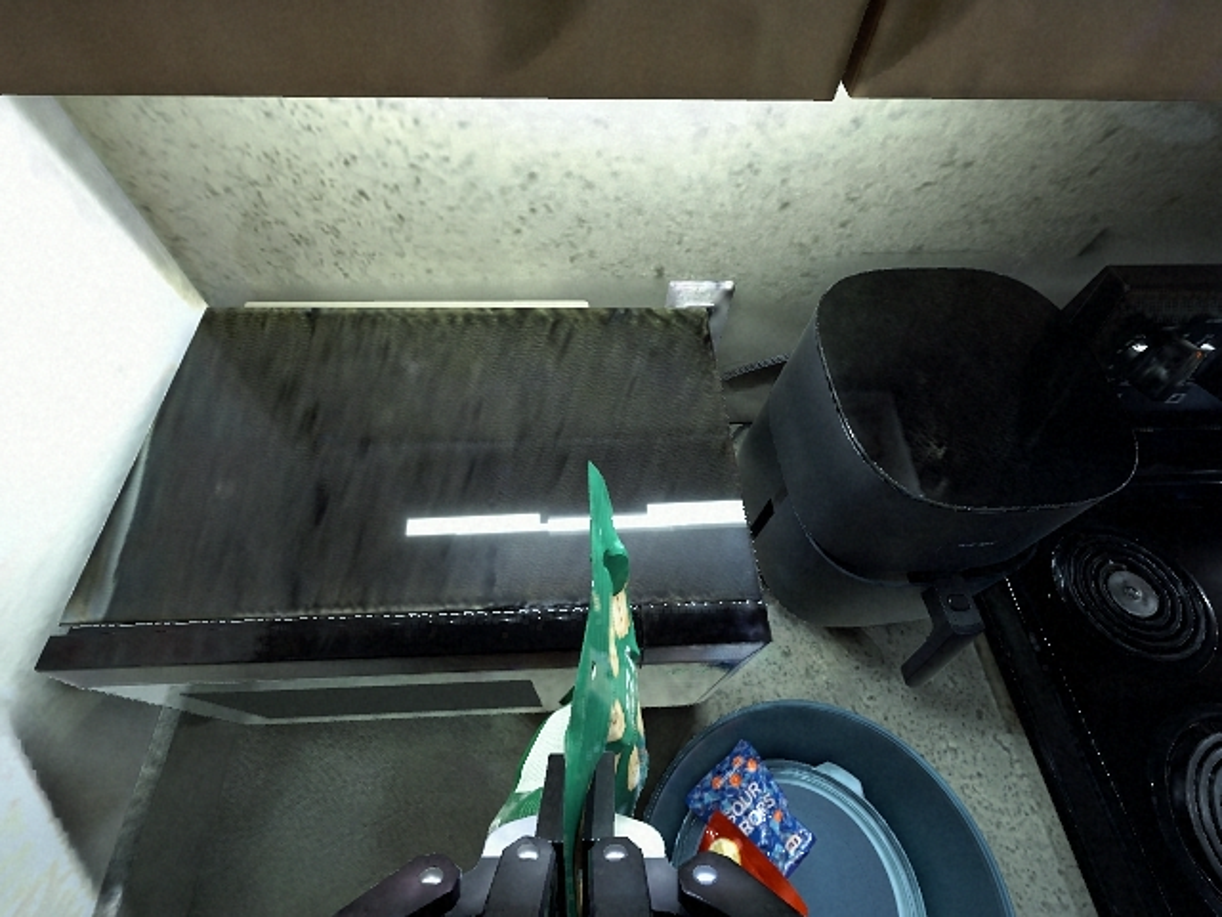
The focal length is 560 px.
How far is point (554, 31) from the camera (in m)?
0.139
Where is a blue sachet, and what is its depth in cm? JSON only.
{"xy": [766, 807], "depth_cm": 51.7}
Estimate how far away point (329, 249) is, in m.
0.525
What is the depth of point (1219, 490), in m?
0.721
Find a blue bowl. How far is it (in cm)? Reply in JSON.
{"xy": [795, 725], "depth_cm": 53.2}
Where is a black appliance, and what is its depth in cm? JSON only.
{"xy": [883, 440], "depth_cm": 45.7}
